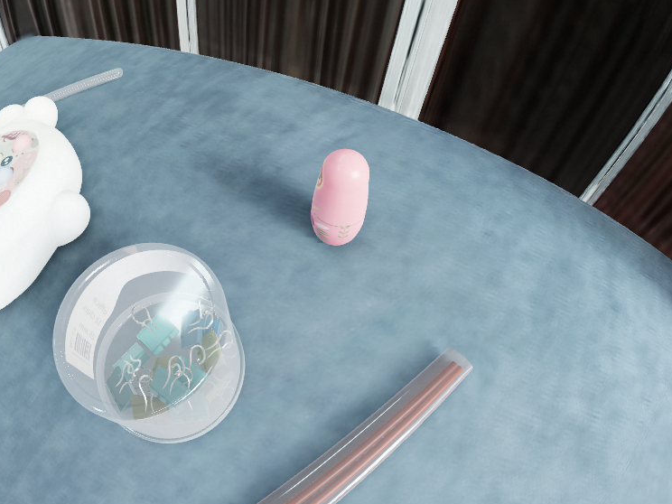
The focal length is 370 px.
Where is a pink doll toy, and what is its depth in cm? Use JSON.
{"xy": [330, 238], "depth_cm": 26.2}
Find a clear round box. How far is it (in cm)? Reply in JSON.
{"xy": [128, 314], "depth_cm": 16.3}
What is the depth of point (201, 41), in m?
0.600
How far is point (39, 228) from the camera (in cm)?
22.5
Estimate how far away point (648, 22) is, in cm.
32.5
